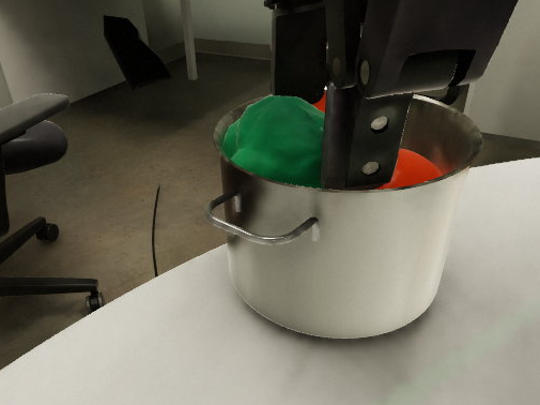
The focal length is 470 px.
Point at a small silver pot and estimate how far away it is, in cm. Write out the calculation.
Location: (379, 239)
Opposite edges: (214, 198), (454, 225)
Span in pixels = √((454 - 214)² + (225 - 198)²) = 242 px
Real span ≈ 8.1 cm
Distance = focal length · real span / span in pixels = 470 · 8.1 / 242 = 15.7 cm
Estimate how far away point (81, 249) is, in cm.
144.3
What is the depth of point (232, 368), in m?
0.170
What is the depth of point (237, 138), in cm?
17.1
